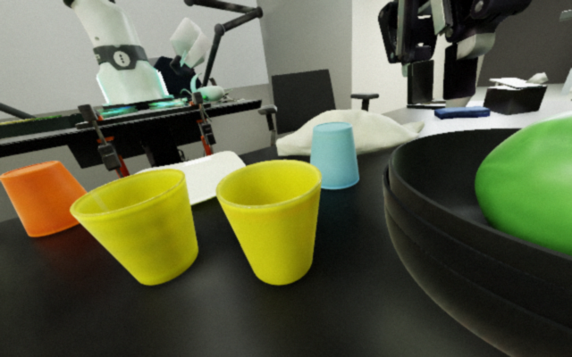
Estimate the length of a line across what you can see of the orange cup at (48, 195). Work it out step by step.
Real size: about 10.0 cm
Edges: (33, 164), (65, 229)
Apparent size = sqrt((65 - 33)^2 + (229 - 164)^2) = 72 px
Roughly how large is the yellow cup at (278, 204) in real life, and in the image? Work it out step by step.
Real size: about 10.0 cm
Edges: (257, 162), (310, 267)
Apparent size = sqrt((310 - 257)^2 + (267 - 162)^2) = 118 px
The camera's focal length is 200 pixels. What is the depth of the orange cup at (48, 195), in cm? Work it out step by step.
Distance = focal length * real size / apparent size = 200 * 10.0 / 72 = 27.8 cm
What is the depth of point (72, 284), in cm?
19.0
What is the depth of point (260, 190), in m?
0.191
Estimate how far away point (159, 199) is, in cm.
14.8
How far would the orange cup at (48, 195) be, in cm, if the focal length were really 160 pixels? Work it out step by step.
Distance = focal length * real size / apparent size = 160 * 10.0 / 72 = 22.2 cm
